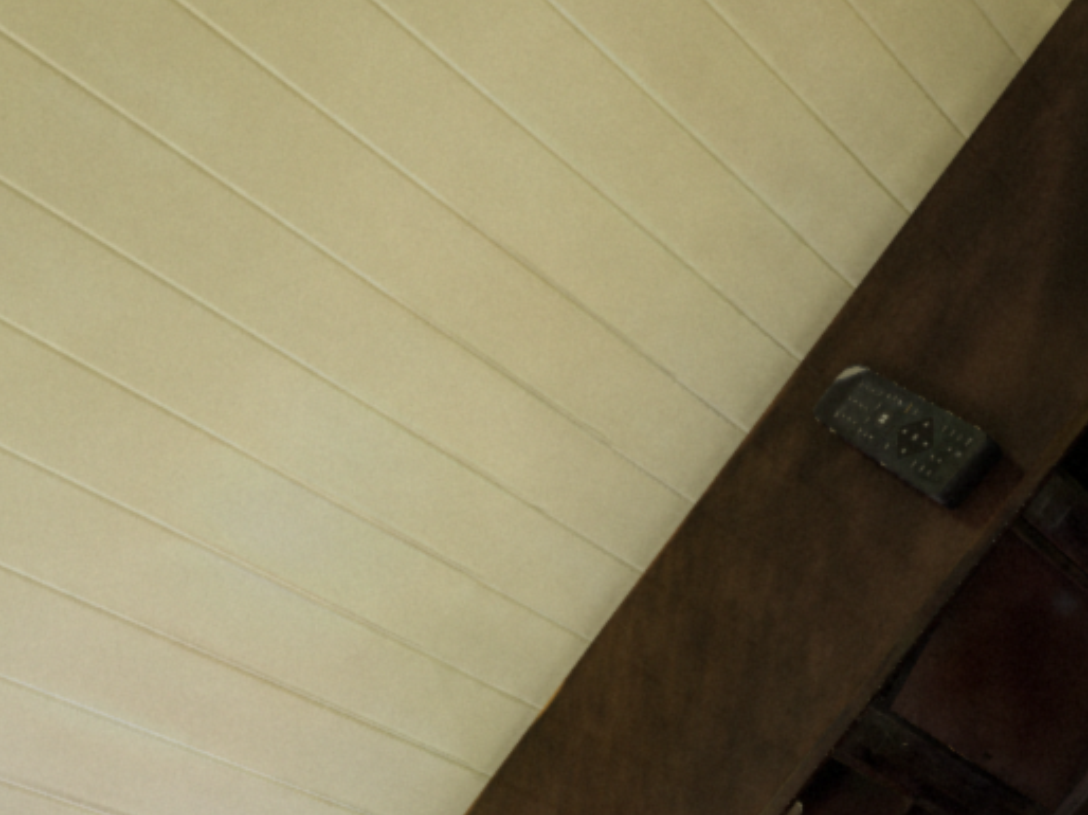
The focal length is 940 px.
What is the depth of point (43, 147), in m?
0.63
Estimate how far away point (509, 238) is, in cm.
75.3
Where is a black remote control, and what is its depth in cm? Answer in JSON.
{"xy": [896, 432], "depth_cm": 68.3}
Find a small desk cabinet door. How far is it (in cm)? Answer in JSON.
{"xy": [989, 697], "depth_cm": 67.7}
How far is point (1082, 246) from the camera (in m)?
0.68
